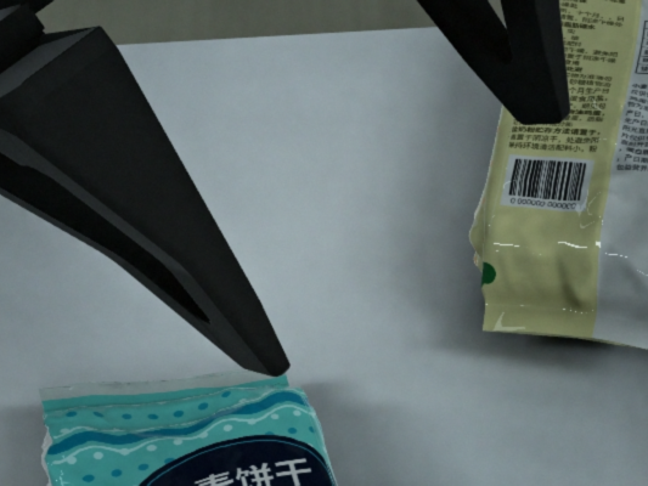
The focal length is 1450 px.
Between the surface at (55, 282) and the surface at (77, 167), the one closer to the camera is the surface at (77, 167).
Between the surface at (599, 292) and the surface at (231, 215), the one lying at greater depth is the surface at (231, 215).
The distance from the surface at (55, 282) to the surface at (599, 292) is 19.5 centimetres.
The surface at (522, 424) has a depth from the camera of 47.5 centimetres.
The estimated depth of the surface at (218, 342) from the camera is 26.4 centimetres.
